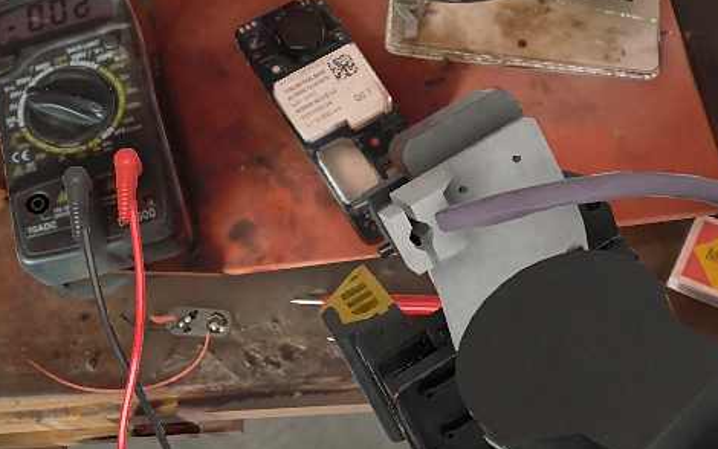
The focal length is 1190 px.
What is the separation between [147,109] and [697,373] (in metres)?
0.307

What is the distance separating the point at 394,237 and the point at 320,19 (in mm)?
209

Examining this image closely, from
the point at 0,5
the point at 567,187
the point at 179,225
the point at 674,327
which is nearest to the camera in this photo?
the point at 674,327

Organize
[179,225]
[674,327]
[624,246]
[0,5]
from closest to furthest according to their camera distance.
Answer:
[674,327] < [624,246] < [179,225] < [0,5]

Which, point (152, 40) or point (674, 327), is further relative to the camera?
point (152, 40)

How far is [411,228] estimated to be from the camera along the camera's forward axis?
1.123ft

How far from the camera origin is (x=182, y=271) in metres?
0.512

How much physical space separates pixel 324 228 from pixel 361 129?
1.84 inches

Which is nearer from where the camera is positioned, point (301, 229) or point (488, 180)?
point (488, 180)

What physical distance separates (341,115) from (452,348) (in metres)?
0.162

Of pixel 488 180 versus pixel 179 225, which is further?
pixel 179 225

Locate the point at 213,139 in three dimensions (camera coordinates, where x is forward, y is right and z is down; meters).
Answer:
(0.532, -0.064, -0.037)

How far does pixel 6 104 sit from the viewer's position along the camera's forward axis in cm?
51.3

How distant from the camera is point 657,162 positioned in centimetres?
51.6

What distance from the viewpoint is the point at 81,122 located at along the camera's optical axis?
50.5 cm

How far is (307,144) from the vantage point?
1.711 feet

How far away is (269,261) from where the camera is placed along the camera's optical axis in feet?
1.678

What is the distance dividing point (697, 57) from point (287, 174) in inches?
7.64

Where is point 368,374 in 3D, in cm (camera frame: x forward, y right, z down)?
(43.0, 0.4, 5.4)

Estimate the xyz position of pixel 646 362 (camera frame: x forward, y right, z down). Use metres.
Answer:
(0.271, 0.067, 0.032)

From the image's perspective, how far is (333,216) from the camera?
1.695ft

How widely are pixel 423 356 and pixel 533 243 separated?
57 millimetres

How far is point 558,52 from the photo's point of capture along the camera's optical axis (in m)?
0.530
